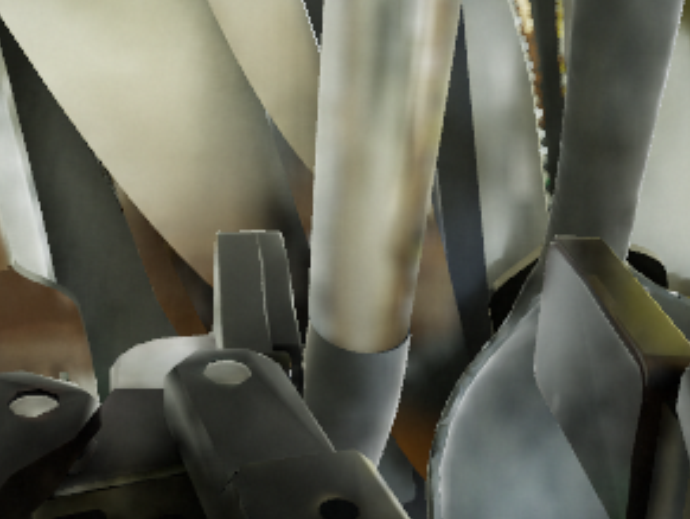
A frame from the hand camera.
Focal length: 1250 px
Q1. Checking: how far is the surface at (171, 20) from my camera right now? Use a full sentence.
A1. The distance between the lens and the surface at (171, 20) is 7.9 in.

Q2. How far is the surface at (245, 15) located from the surface at (484, 15)? Use a full sentence.
A2. The surface at (245, 15) and the surface at (484, 15) are 2.1 in apart.

Q3. What is the direct line distance between the surface at (548, 60) and the surface at (397, 5)? Use a full sentence.
A3. Measured in 3D, the distance from the surface at (548, 60) to the surface at (397, 5) is 2.5 in.

Q4. How far does the surface at (529, 53) sit from the surface at (171, 20)? Use a full sentence.
A4. The 3D distance between the surface at (171, 20) and the surface at (529, 53) comes to 2.7 in.

Q5. depth from camera for the surface at (484, 15)
Use a full sentence.
A5. The surface at (484, 15) sits 9.0 in from the camera.

Q6. What's the camera depth reading for the surface at (643, 8)? Use a full sentence.
A6. The image puts the surface at (643, 8) at a depth of 7.5 in.

